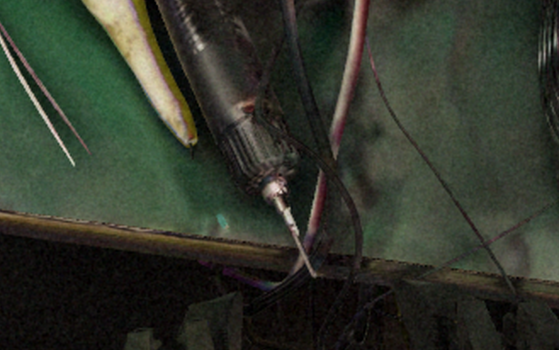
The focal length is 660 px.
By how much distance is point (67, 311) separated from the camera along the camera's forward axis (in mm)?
1038

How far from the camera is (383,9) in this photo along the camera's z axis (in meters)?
0.347

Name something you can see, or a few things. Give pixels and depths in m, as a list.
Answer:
- black electric screwdriver [199, 26]: 0.301 m

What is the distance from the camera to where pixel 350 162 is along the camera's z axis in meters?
0.312

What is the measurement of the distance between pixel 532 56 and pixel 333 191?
13.4cm

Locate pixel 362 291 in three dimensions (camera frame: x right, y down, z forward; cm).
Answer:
(4.0, 5.6, 31.6)

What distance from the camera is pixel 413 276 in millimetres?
291

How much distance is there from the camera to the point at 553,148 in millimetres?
312

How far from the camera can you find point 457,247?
29.4 cm

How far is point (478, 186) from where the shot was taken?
0.306 m

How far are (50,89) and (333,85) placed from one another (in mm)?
144

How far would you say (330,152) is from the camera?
27.8 cm

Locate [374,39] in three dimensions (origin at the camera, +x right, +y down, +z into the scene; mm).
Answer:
(49, -70, 339)
